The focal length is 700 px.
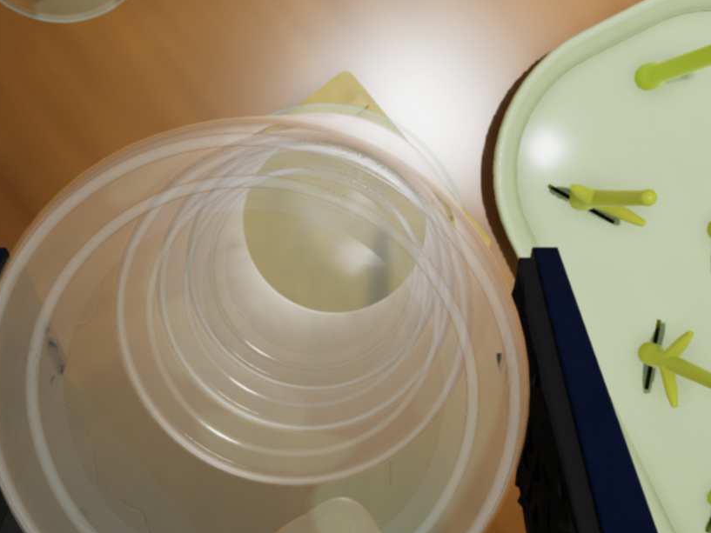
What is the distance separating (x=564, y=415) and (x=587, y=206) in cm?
24.0

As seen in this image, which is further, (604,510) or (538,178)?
(538,178)

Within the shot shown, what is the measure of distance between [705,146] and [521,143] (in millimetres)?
83

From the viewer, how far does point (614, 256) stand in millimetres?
321

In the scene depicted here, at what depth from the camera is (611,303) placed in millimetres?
325

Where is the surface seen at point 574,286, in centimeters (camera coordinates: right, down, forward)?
(10.3, 0.9, 32.5)

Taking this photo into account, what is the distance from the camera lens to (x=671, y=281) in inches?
12.65

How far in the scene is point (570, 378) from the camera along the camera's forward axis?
8.6 cm

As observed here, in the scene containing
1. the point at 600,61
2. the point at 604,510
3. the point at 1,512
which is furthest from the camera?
the point at 600,61

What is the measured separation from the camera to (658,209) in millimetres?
316

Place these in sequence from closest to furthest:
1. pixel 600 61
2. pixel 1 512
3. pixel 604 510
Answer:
pixel 604 510 → pixel 1 512 → pixel 600 61

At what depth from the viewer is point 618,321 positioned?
0.326 m

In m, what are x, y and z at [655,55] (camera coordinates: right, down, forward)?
(0.135, -0.095, 0.308)

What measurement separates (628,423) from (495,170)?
13.9 cm

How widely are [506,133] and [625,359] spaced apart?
0.122m

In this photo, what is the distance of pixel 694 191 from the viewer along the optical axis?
0.315 metres

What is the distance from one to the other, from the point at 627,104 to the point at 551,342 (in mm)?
254

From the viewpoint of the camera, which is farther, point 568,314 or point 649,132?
point 649,132

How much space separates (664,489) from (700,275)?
0.107m

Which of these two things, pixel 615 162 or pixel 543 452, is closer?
pixel 543 452

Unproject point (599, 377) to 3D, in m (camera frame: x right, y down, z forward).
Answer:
(0.030, 0.014, 0.086)

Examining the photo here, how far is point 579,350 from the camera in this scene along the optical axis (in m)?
0.089

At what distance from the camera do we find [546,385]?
0.087 m
